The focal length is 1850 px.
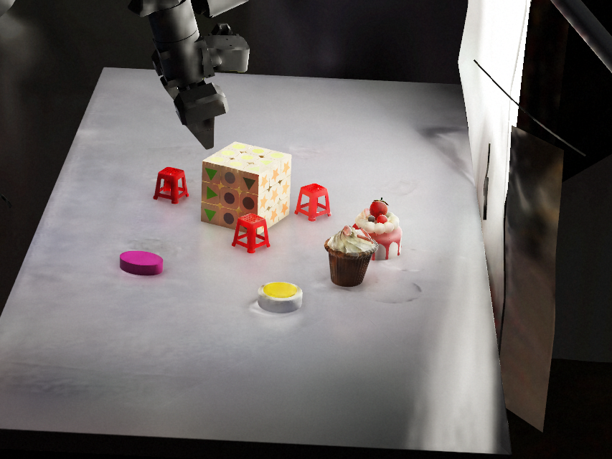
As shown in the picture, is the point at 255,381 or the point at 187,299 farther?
the point at 187,299

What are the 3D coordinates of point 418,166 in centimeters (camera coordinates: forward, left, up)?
(271.1, -16.5, 9.3)

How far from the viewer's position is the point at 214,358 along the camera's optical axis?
6.989 feet

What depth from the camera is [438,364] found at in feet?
7.015

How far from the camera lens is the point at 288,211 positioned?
251.9 cm

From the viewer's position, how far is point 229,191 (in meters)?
2.451

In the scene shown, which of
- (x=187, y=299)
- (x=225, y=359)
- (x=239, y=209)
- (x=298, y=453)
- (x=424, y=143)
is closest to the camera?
(x=298, y=453)

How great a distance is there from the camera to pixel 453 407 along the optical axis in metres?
2.047

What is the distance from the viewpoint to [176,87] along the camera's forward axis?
241.9 centimetres

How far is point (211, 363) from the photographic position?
211.7 cm

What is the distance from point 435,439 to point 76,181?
831 millimetres

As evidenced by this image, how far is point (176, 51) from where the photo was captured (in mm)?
2323

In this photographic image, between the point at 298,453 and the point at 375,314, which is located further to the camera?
the point at 375,314

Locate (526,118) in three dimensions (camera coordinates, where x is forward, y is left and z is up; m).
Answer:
(2.464, -0.293, 0.148)

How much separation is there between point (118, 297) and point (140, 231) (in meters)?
0.205

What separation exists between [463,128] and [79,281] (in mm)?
801

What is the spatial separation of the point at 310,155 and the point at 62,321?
2.125 feet
